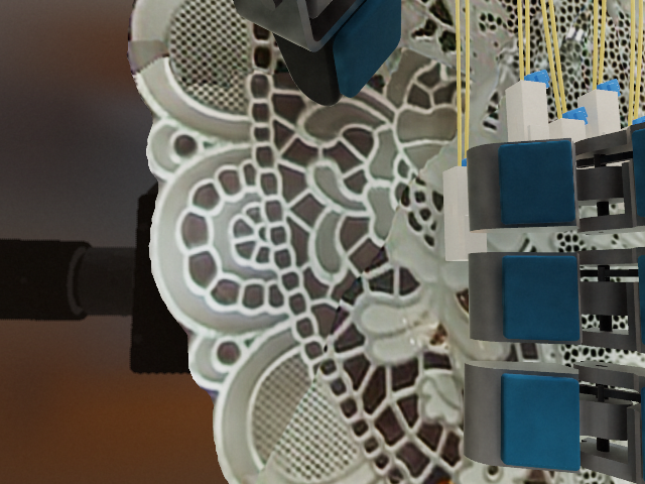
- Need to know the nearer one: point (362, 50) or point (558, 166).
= point (362, 50)
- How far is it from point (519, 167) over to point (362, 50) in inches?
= 2
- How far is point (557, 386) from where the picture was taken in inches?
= 5
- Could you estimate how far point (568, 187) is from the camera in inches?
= 5
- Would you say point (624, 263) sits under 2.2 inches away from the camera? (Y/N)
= N.
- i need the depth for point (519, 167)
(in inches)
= 5
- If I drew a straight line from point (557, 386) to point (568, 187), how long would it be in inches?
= 2
